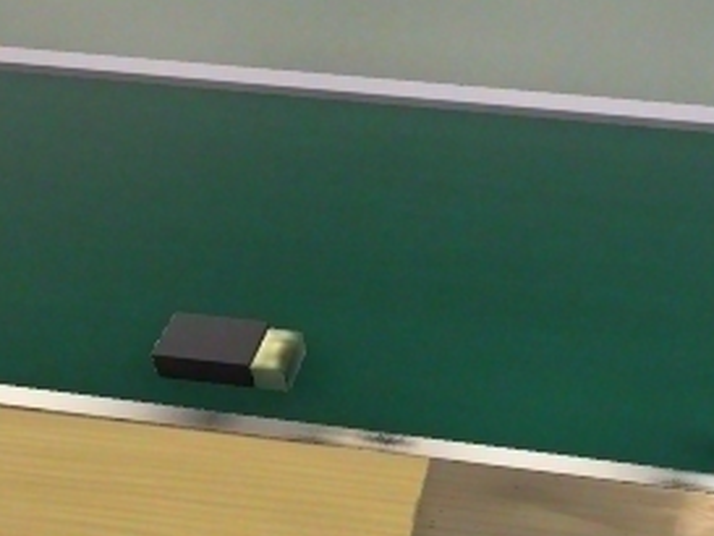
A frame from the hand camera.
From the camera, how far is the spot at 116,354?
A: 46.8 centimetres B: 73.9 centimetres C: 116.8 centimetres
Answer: A
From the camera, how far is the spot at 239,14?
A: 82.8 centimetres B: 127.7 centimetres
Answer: A
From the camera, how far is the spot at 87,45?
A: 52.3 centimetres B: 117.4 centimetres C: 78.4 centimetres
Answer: C
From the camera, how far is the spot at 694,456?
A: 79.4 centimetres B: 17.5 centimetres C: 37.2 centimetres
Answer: C
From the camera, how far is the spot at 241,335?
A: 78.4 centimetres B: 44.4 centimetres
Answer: B
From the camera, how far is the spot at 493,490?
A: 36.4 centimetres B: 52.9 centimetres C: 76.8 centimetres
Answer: A
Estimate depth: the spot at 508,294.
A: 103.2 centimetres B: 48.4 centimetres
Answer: B
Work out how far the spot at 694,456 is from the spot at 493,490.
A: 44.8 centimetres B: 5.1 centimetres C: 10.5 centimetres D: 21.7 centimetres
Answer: C
